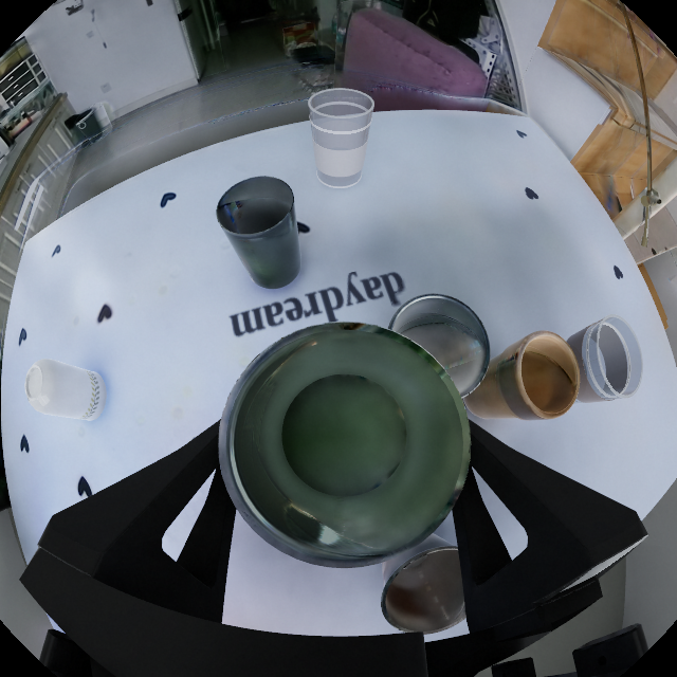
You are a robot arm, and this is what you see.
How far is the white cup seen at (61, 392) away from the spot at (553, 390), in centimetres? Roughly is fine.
47
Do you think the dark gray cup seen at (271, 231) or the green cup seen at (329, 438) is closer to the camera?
green cup
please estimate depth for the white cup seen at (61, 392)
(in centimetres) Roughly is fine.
22
